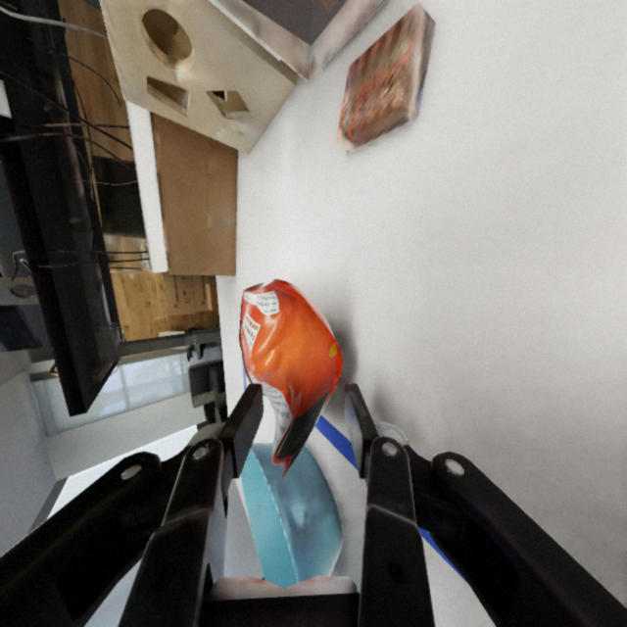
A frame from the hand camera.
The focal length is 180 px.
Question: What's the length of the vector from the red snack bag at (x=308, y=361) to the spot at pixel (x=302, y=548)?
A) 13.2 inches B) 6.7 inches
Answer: B

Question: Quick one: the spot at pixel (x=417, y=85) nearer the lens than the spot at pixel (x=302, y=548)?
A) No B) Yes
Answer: B

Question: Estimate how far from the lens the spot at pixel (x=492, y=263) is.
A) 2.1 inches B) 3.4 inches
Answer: B

